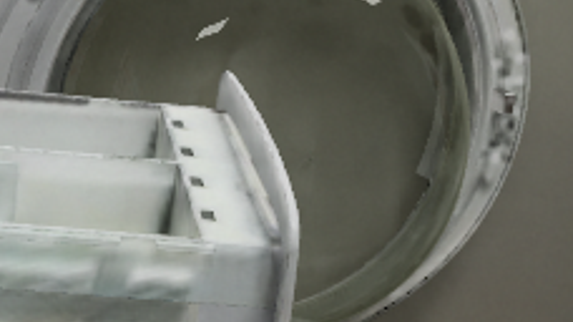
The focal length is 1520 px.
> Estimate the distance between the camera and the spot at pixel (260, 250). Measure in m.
0.418 m
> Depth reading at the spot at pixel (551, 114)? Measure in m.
1.528 m
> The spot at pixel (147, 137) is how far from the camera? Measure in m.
0.520 m
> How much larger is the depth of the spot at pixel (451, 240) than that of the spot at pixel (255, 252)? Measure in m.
1.055 m
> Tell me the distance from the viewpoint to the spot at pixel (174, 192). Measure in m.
0.469 m
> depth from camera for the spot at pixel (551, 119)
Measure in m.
1.530 m
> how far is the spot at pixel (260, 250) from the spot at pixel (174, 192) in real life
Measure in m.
0.061 m
